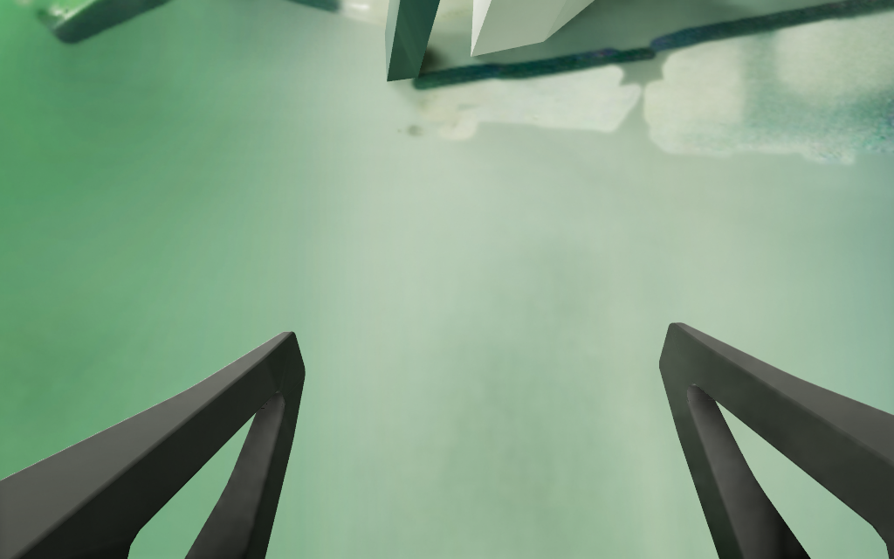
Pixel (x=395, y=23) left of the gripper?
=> Yes.
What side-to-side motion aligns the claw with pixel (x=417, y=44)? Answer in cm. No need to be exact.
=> 4 cm to the left.
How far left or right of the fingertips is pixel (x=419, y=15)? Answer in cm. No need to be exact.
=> 4 cm to the left.
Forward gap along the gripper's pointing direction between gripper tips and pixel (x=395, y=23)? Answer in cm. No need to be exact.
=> 39 cm.
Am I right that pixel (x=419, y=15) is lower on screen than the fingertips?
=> No.
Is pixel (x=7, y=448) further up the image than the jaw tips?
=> No.
